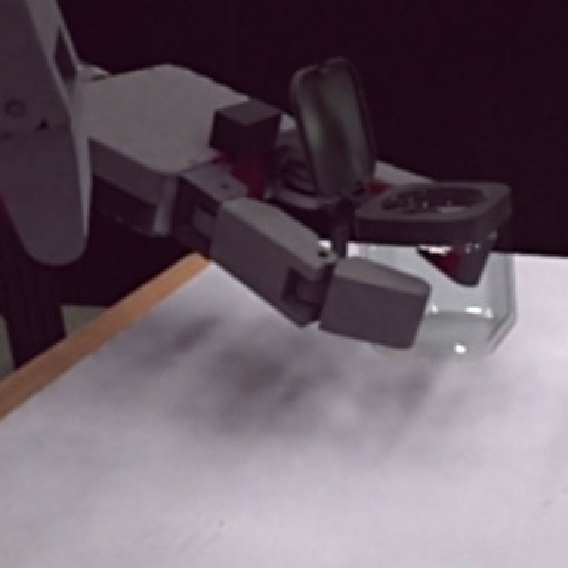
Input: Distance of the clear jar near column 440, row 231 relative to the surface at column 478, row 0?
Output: approx. 152.7 cm
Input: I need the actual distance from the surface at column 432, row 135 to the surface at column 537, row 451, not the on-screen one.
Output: approx. 155.0 cm
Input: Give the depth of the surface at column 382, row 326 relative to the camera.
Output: approx. 49.9 cm
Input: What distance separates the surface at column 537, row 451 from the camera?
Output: approx. 49.6 cm
